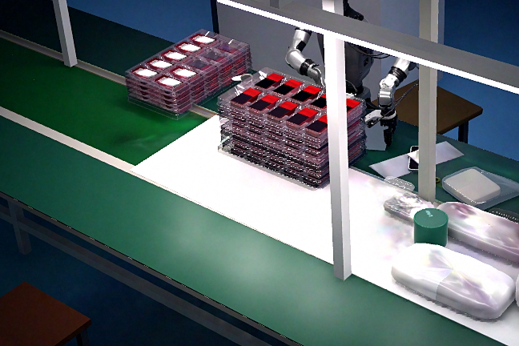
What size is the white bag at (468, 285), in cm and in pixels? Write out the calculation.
True span ~ 38.7 cm
Opposite edges: (398, 254), (510, 304)
Span in the image = sqrt((510 - 398)**2 + (304 - 254)**2) = 123 px
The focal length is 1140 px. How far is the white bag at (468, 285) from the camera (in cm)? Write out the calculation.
Distance from the camera = focal length * true span / span in the image = 1140 * 38.7 / 123 = 358.7 cm
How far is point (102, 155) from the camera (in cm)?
430.9
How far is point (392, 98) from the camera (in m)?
4.12
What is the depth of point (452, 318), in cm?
339.9
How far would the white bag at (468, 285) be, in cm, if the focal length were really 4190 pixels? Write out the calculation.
Distance from the camera = focal length * true span / span in the image = 4190 * 38.7 / 123 = 1318.3 cm
